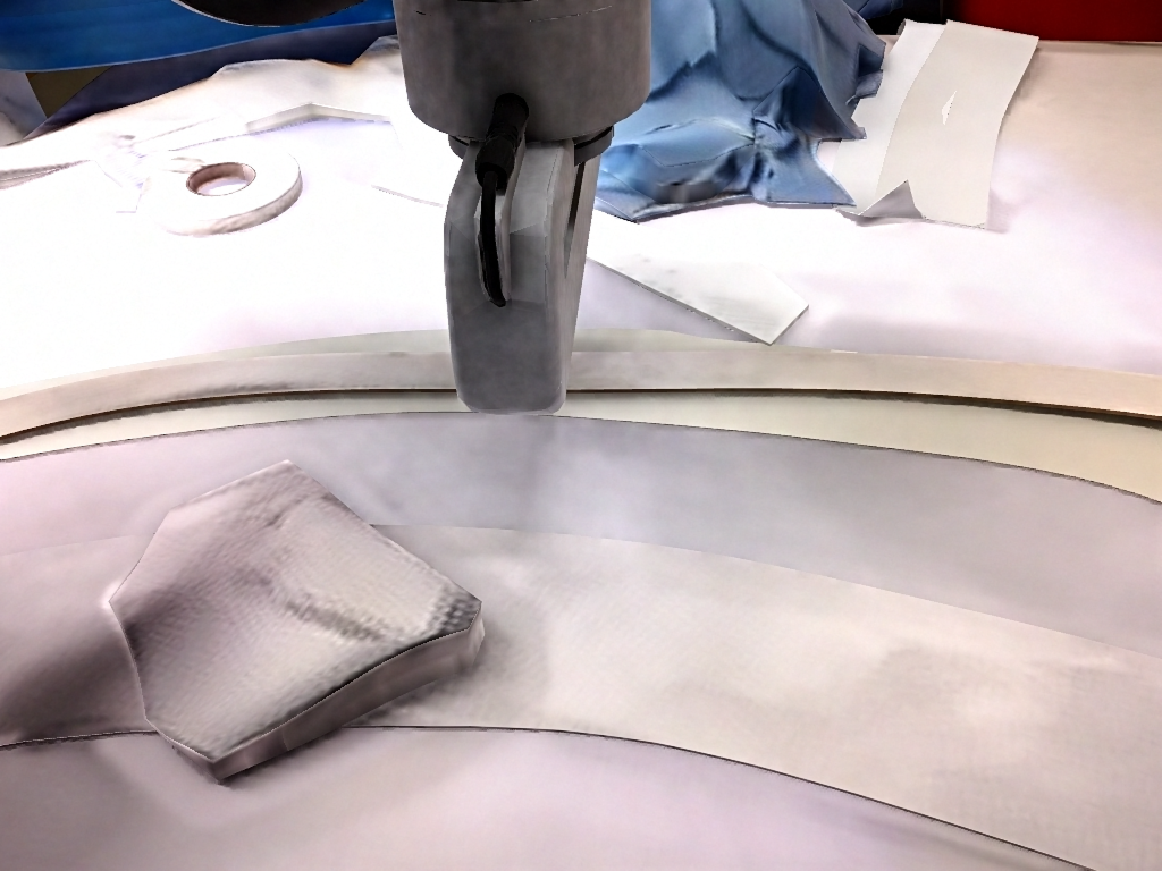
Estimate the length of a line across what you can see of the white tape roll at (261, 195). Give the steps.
Physical size ≈ 9.0 cm
Opposite edges: (144, 204), (300, 173)
Apparent size = sqrt((300 - 144)^2 + (204 - 173)^2) = 159 px
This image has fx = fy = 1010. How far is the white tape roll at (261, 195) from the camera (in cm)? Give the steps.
Distance = focal length * physical size / apparent size = 1010 * 9.0 / 159 = 57.2 cm
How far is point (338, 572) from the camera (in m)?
0.360
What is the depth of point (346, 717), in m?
0.328
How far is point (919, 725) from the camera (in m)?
0.318
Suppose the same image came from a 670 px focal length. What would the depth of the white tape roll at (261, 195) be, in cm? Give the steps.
Distance = focal length * physical size / apparent size = 670 * 9.0 / 159 = 37.9 cm
